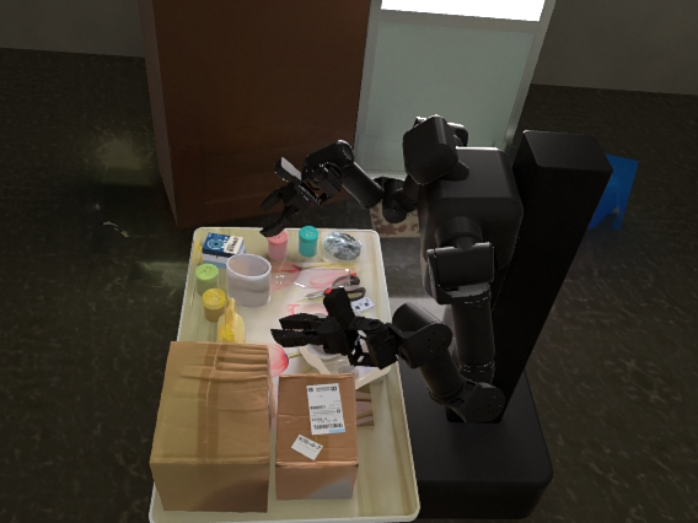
Q1. Estimate the true distance between the white container at (247,289) and the brown cardboard box at (306,425).
(1) 0.5 ft
(2) 1.7 ft
(3) 0.8 ft
(4) 1.1 ft
A1. 2

Q2. Which one is closer up, the brown cardboard box at (306,425) or the clear bottle at (316,281)?
(1) the clear bottle
(2) the brown cardboard box
A2. 2

Q3. distance camera point (472,497)
(1) 3.3 ft
(2) 6.6 ft
(3) 27.4 ft
(4) 13.5 ft
A3. 2

Q4. Which has the larger depth value, point (434,123) or the white container at (247,289)?
(1) the white container at (247,289)
(2) point (434,123)
A4. 1

Q5. Give the depth of point (522,395) relative to the camera.
(1) 7.3 ft
(2) 3.0 ft
(3) 1.9 ft
(4) 4.7 ft
A5. 1

